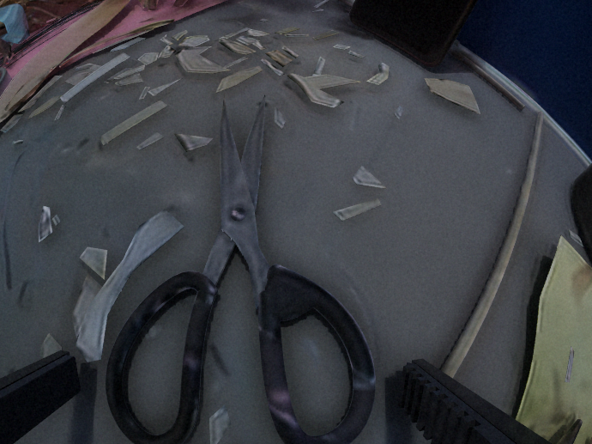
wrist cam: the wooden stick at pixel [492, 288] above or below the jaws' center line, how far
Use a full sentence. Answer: In the end effector frame, the vertical misalignment between the approach axis and the wooden stick at pixel [492, 288] is 0.9 in up.
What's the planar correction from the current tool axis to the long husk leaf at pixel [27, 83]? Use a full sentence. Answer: The sideways and vertical offset from the gripper's axis to the long husk leaf at pixel [27, 83] is 6.4 in left and 6.0 in up.
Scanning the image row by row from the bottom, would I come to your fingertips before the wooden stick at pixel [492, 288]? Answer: Yes.
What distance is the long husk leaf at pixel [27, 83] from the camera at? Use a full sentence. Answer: The distance between the lens and the long husk leaf at pixel [27, 83] is 5.6 in.
